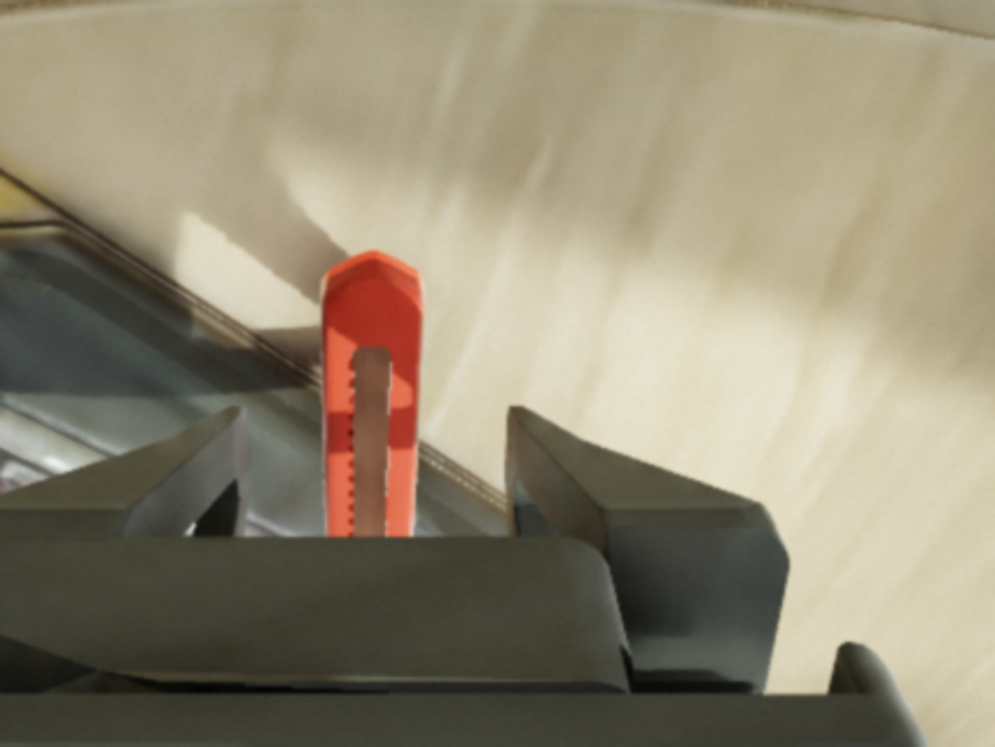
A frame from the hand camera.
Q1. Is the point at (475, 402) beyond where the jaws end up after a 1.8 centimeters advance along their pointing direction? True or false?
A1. True.

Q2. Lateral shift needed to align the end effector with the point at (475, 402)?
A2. About 1.9 centimeters to the right, I think.

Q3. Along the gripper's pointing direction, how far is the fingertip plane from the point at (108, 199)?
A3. About 1.6 centimeters.

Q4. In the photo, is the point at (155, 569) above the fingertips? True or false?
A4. False.

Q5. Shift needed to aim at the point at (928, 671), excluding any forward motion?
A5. The offset is 13.7 centimeters to the right and 10.1 centimeters down.

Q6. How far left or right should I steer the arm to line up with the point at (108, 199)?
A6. Should be 4.5 centimeters to the left.

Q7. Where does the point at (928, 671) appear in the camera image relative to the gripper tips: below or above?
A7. The point at (928, 671) appears below the gripper tips in the camera image.

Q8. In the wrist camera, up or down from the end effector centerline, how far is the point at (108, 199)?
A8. Shift 3.8 centimeters up to line up.

